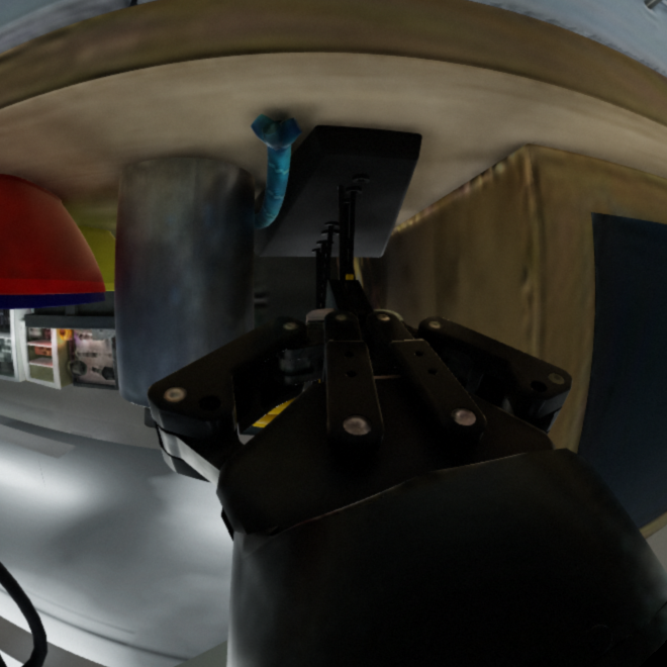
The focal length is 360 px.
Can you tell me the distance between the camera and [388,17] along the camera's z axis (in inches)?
3.60

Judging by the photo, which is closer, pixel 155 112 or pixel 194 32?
pixel 194 32

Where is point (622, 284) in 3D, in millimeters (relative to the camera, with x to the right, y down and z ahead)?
(181, -22, 172)

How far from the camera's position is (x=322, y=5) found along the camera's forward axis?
8.9 centimetres

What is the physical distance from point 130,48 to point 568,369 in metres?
0.259

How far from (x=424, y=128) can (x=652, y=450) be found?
0.944 feet

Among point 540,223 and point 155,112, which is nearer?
point 155,112

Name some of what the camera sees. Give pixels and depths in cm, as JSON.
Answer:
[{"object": "red bowl", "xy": [36, 251], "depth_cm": 15.9}]

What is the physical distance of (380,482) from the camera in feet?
0.227

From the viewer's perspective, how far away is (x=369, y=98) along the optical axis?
0.125 metres

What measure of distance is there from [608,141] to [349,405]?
0.203 meters

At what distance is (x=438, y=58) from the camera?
0.095m

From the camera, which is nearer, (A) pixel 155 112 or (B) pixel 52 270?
(A) pixel 155 112

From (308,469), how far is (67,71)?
16.2 centimetres

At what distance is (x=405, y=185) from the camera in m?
0.191

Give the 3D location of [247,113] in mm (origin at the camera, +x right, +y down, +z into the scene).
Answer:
(-37, -97, 135)

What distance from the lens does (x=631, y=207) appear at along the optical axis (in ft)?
0.551

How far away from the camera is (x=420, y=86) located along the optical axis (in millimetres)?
114
